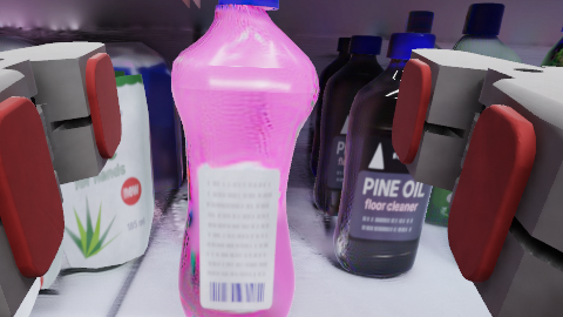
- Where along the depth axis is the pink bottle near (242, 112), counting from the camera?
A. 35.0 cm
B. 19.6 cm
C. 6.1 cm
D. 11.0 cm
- B
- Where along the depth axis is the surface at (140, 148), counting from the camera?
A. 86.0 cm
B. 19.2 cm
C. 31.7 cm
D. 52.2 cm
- C
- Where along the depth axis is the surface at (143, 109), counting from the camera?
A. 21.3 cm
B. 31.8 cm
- B
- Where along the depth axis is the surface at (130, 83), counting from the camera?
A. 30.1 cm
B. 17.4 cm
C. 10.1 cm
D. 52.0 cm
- A
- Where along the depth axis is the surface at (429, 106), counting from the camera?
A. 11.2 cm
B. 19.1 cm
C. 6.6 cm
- A
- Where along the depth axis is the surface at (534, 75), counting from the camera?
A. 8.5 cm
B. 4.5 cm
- A
